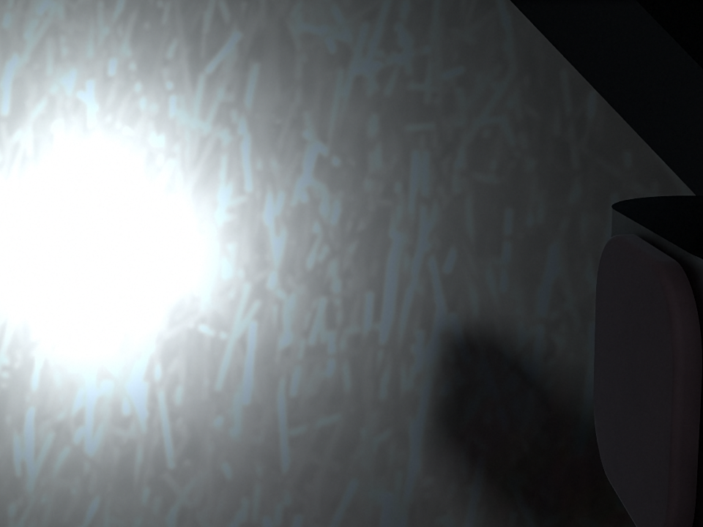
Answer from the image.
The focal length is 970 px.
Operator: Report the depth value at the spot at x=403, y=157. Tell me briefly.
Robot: Roughly 34.2 centimetres from the viewpoint.
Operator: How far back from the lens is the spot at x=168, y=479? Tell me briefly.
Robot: The spot at x=168, y=479 sits about 34.1 centimetres away.
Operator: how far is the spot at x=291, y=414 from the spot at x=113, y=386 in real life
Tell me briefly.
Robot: Around 6.5 centimetres.
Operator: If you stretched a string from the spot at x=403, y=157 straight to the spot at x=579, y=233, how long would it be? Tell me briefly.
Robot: Around 6.7 centimetres.
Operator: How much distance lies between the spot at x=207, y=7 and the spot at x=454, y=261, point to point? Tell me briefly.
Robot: ~12.7 centimetres
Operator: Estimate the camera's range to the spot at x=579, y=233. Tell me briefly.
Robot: It's about 33.7 centimetres away.
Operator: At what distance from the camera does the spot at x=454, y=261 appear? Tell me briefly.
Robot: Roughly 33.9 centimetres from the viewpoint.
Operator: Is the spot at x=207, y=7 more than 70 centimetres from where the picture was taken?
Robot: nope
